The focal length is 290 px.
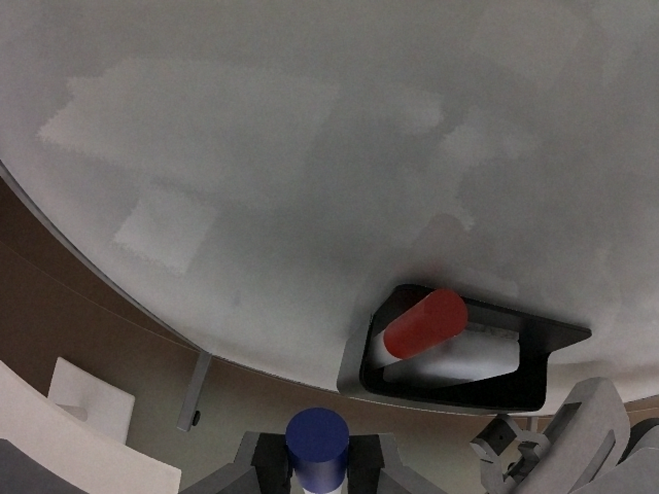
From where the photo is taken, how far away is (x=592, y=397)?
0.133 metres

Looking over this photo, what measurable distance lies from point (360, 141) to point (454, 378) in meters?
0.143

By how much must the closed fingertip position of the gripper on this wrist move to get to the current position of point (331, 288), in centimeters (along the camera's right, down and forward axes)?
(0.4, -4.7, 5.6)

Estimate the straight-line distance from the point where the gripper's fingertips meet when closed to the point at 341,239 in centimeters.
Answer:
7.2

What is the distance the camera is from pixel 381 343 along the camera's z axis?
0.429 feet

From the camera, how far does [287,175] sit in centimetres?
8.0

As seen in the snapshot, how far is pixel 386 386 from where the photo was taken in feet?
0.646

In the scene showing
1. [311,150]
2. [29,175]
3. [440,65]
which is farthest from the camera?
[29,175]

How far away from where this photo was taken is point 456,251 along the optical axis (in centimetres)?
9.1

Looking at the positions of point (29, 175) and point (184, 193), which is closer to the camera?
point (184, 193)

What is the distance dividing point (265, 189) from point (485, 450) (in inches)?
7.52

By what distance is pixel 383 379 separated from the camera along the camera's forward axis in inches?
7.84

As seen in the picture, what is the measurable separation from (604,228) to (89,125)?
0.572ft

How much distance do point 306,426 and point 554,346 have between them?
155 mm

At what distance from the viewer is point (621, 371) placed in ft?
0.583

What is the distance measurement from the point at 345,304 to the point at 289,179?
88mm

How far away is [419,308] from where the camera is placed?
95mm

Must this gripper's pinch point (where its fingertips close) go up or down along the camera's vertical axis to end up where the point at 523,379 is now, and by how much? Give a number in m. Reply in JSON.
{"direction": "down", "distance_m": 0.025}

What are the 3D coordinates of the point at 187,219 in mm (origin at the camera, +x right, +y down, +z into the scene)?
(-61, -12, 116)

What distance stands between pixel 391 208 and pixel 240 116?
0.048 m

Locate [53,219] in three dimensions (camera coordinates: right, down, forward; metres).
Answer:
(-0.249, -0.025, 0.182)

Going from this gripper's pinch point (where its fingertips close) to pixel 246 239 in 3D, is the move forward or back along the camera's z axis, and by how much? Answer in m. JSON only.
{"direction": "forward", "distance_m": 0.035}

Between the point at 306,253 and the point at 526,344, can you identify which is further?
the point at 526,344

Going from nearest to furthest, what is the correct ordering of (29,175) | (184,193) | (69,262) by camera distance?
(184,193), (29,175), (69,262)

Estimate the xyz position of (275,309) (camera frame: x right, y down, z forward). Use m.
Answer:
(-0.036, 0.042, 0.191)

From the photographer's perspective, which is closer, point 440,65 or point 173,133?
point 440,65

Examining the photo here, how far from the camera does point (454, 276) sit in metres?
0.104
